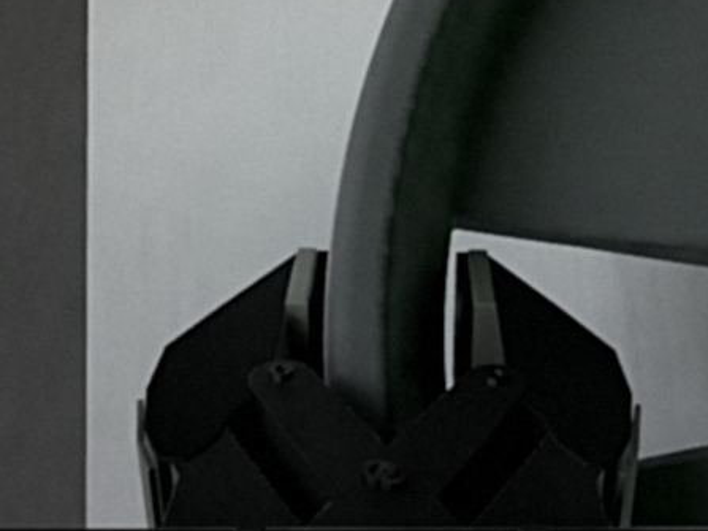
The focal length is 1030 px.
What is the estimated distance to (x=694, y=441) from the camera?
285 mm

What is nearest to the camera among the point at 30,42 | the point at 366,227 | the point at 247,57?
the point at 366,227

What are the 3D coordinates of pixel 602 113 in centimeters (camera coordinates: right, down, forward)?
(4.3, -2.6, 17.6)

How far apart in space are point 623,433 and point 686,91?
0.07 m

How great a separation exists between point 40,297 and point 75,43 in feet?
1.26

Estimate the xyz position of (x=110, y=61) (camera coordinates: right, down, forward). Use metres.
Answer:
(-0.103, -0.087, 0.438)

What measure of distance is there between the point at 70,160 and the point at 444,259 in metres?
1.40

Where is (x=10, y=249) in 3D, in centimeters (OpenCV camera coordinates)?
(-50.4, -2.4, 153.0)

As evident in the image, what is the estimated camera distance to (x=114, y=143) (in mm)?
427

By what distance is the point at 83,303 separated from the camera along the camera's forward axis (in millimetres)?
1432

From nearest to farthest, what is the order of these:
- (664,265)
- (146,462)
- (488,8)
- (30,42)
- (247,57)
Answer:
1. (146,462)
2. (488,8)
3. (664,265)
4. (247,57)
5. (30,42)

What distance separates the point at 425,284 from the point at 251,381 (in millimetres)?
42

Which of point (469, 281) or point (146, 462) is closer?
point (146, 462)

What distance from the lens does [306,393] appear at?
5.24 inches

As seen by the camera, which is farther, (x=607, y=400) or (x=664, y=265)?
(x=664, y=265)

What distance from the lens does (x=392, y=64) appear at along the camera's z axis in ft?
0.51

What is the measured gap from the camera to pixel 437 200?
0.17 m

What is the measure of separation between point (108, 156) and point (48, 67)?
1223 mm

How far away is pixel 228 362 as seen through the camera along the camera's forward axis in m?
0.14

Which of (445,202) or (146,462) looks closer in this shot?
(146,462)

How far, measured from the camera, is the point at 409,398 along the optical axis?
0.521 ft

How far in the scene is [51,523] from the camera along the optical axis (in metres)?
1.38

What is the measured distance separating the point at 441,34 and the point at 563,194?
3.8 cm
